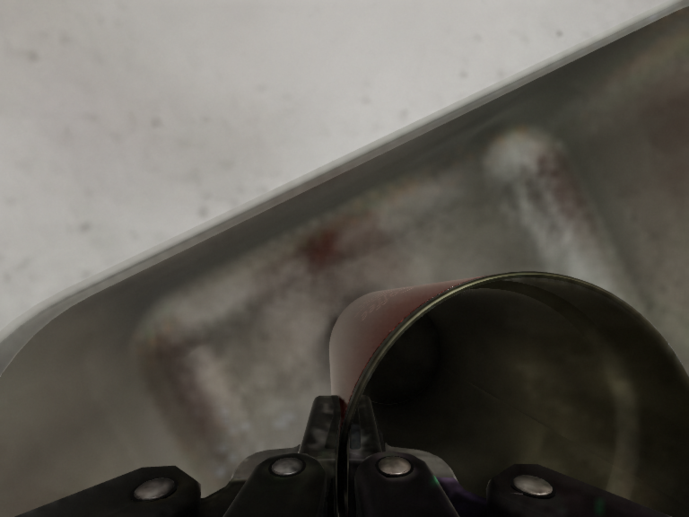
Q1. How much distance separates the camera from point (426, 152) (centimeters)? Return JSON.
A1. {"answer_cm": 19.8}

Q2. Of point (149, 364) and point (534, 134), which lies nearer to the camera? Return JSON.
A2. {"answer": "point (149, 364)"}

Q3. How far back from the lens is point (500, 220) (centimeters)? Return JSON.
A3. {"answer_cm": 25.0}

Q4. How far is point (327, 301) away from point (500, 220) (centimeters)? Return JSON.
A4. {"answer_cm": 13.2}

